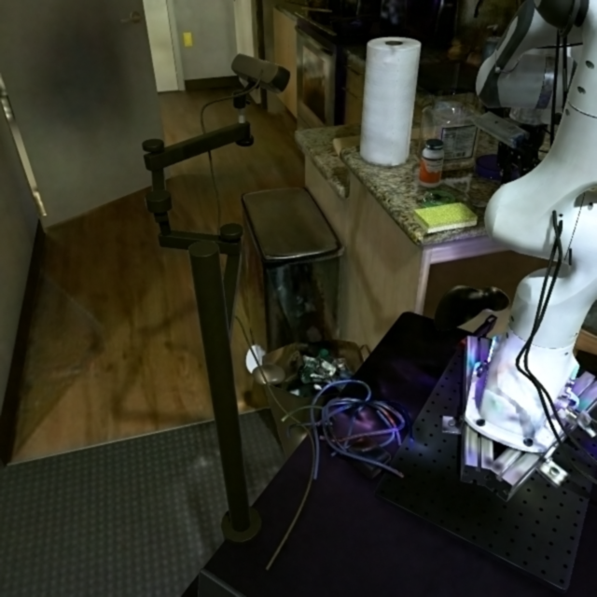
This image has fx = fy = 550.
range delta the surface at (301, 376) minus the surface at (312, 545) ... 0.88 m
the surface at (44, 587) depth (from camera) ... 1.53 m
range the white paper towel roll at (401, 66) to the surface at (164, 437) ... 1.42 m
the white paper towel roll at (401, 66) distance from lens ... 1.28 m
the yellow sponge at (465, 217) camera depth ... 1.16 m
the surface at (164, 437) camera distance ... 1.94 m
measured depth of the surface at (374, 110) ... 1.36 m
